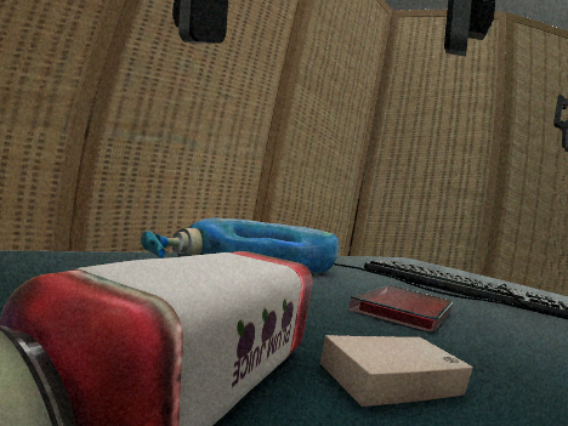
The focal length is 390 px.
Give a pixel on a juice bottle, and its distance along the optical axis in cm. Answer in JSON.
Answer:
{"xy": [111, 357], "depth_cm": 7.9}

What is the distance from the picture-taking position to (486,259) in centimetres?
113.9

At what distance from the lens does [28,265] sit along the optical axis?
1.022ft

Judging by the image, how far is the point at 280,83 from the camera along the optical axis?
99.2 centimetres

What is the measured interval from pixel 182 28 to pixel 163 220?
72.2cm

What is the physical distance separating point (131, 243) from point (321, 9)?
2.793 ft

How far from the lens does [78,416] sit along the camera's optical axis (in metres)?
0.074

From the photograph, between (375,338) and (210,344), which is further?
(375,338)

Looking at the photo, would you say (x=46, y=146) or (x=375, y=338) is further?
(x=46, y=146)

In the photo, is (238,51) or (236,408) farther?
(238,51)

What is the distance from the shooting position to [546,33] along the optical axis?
3.587 ft

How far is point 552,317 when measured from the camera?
0.487 m

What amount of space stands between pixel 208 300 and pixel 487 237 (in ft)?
4.051

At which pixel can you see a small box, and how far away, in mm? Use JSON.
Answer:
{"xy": [437, 376], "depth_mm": 177}

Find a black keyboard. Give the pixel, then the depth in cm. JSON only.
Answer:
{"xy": [410, 276], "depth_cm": 62.9}

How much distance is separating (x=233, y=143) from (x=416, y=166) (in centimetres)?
69.8

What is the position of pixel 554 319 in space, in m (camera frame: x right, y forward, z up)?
(0.409, 0.468, -0.153)

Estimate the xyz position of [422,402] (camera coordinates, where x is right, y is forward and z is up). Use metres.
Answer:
(0.072, 0.175, -0.099)

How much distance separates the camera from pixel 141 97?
2.405 ft

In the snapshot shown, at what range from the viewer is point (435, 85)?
50.47 inches
